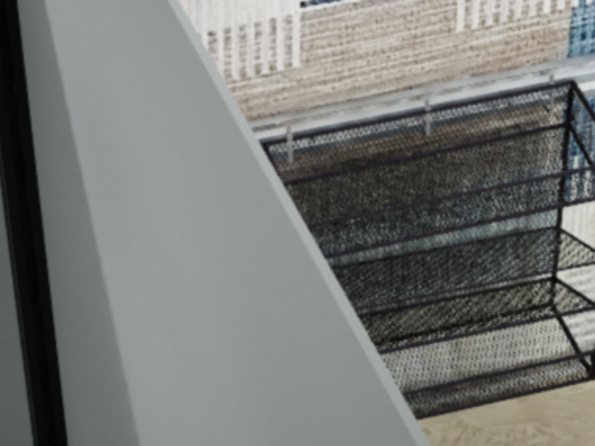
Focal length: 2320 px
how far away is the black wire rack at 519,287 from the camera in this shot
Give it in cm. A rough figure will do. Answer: 237 cm.
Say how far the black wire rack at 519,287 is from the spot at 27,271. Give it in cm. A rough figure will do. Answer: 53 cm.
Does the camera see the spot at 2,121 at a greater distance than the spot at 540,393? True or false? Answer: False.
